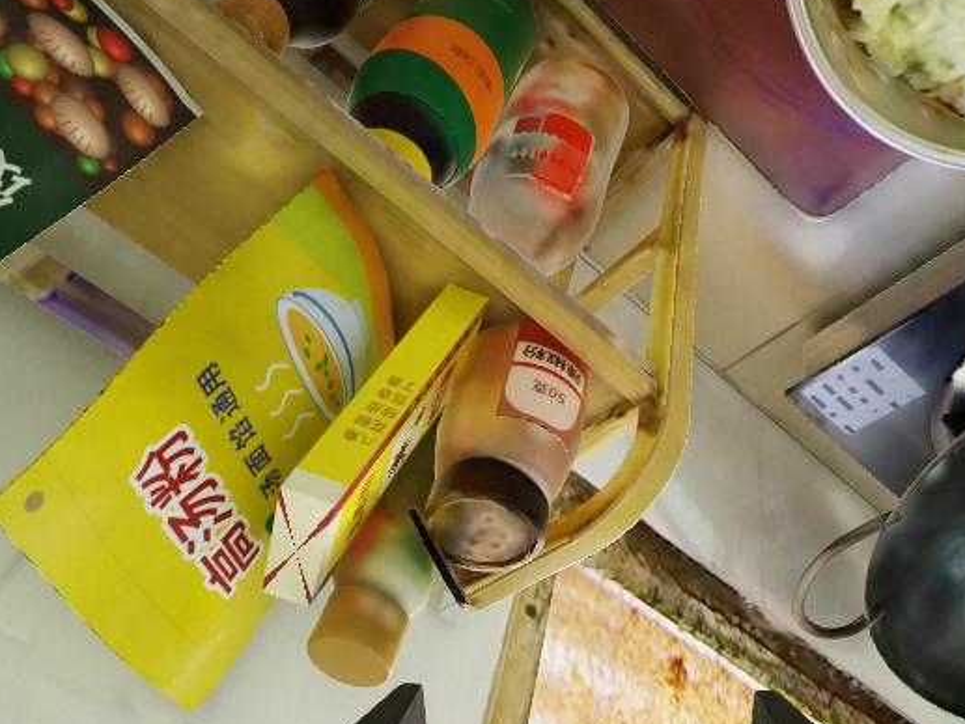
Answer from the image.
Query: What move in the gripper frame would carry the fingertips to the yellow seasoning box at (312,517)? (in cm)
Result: Left: 9.2 cm, down: 5.7 cm, forward: 15.4 cm.
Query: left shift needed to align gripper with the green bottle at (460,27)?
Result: Yes.
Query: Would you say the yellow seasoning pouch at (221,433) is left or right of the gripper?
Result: Left.
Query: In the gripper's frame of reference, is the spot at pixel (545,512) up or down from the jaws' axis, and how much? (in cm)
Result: Down: 7.2 cm.
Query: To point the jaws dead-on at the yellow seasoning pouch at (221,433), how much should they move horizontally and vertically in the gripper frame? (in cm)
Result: Left: 12.8 cm, down: 3.5 cm.
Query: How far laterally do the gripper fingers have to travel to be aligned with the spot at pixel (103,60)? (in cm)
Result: Left: 17.7 cm.
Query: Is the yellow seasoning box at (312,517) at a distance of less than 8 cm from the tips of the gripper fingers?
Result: No.
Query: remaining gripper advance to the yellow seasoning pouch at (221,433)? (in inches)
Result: About 6.8 in.
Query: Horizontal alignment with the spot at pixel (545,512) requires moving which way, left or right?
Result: Left.
